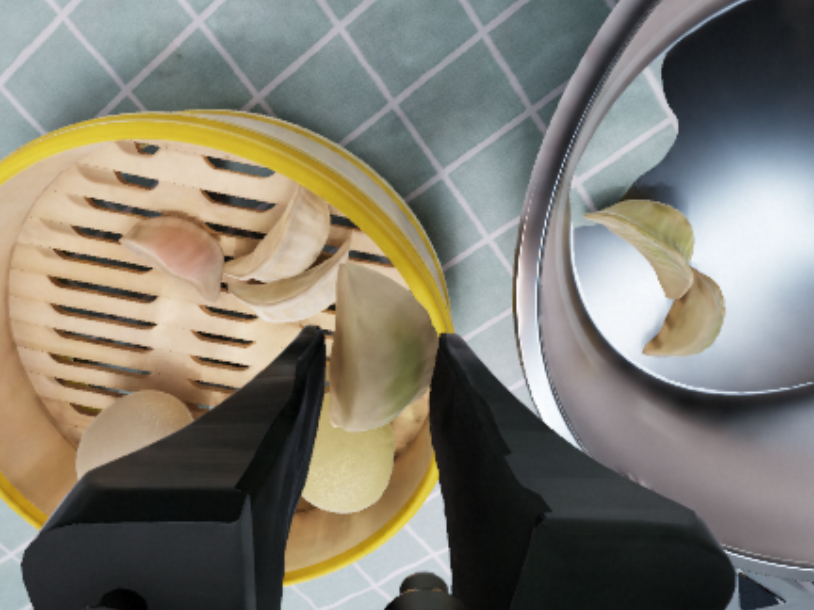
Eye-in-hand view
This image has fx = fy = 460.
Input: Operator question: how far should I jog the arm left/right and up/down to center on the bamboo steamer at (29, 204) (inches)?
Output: 6.1 inches to the left, 0.6 inches up
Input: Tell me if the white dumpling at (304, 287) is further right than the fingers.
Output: no
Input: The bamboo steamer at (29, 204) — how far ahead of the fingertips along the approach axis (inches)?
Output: about 3.5 inches
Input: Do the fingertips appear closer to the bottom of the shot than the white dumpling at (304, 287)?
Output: yes
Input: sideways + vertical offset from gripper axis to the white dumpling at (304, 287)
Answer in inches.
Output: 1.3 inches to the left, 0.5 inches down
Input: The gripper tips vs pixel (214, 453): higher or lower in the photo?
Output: higher
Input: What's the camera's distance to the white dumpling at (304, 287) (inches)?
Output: about 7.4 inches
